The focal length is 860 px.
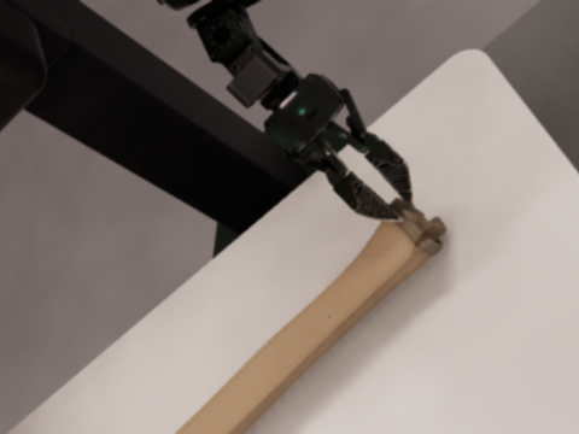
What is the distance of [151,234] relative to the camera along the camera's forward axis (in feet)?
8.581

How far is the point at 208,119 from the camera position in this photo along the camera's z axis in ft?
5.192

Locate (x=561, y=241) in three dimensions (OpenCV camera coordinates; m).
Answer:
(0.270, 0.025, 0.860)

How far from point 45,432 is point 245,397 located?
0.457 metres

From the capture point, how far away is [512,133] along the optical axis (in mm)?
953

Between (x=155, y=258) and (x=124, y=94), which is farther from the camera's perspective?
(x=155, y=258)

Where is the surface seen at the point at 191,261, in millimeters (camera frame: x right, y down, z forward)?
(-279, 125, 2449)

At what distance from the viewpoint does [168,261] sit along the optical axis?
98.95 inches

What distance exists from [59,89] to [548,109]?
1.067m

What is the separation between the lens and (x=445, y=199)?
0.975 metres

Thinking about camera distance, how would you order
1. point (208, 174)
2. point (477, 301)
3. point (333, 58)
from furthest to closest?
point (333, 58) > point (208, 174) > point (477, 301)

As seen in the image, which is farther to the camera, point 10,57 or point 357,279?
point 10,57

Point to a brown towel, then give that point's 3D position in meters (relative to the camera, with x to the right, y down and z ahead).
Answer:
(382, 261), at (0.100, 0.047, 0.921)

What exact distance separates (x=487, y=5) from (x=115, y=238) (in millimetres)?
1336

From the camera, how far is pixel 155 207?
2.657 metres

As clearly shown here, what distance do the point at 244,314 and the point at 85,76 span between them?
0.516 metres

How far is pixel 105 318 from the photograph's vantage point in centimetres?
259.2

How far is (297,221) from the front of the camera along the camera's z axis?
1116mm
